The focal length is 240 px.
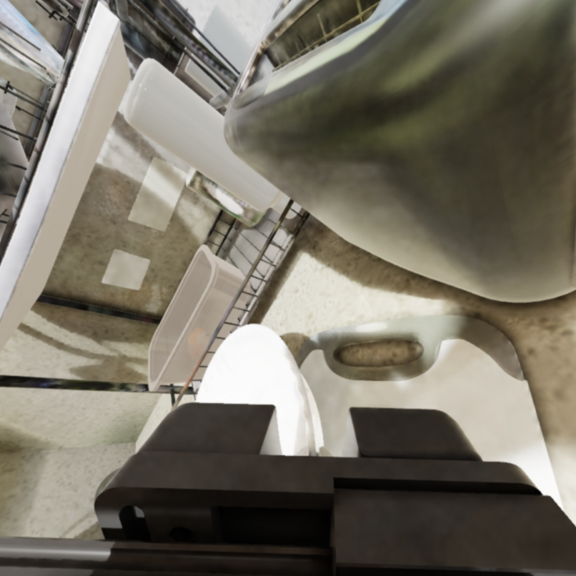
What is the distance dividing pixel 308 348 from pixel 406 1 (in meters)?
0.28

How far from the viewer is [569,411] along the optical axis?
0.398 ft

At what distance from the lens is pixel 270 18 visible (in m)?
0.18

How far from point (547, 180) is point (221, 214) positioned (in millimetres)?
526

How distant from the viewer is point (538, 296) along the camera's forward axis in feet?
0.44

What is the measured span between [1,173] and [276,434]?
1.189 feet

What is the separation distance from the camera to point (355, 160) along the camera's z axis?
0.09 m

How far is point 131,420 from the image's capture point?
2.231 ft

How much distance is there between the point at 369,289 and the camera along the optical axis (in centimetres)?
26.9

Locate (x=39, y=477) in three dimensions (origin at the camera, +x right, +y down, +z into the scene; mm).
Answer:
(-503, 403, 572)

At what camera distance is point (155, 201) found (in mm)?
495

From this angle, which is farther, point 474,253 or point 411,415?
point 474,253

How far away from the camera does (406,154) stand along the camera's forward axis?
70 millimetres

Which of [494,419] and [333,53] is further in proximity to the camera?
[494,419]

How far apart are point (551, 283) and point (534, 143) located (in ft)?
0.36

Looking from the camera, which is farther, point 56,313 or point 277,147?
point 56,313

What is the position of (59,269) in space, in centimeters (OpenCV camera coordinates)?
(-38.3, -2.6, 48.9)
